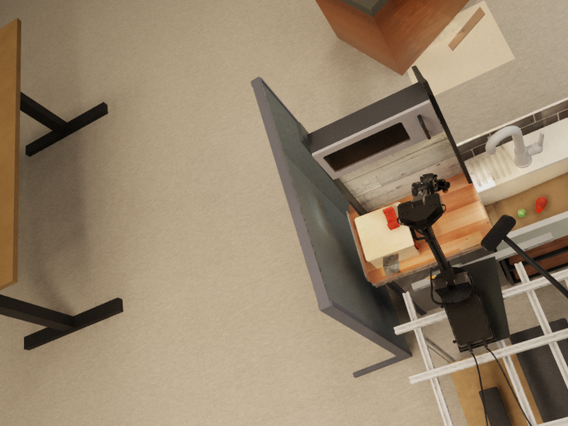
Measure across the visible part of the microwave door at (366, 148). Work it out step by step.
Actual size ≈ 31.6 cm
Edges: (323, 168), (436, 116)
Apparent size = √((436 - 323)² + (168 - 116)²) = 124 px
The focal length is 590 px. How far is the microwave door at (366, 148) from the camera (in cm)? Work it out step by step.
Distance from the camera = focal length · actual size / apparent size = 590 · 31.6 / 124 = 150.4 cm
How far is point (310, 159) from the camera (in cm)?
212.9
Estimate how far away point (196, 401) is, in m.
2.59
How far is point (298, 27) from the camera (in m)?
3.10
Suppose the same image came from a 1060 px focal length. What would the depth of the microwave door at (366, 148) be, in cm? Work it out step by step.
Distance from the camera = focal length · actual size / apparent size = 1060 · 31.6 / 124 = 270.1 cm
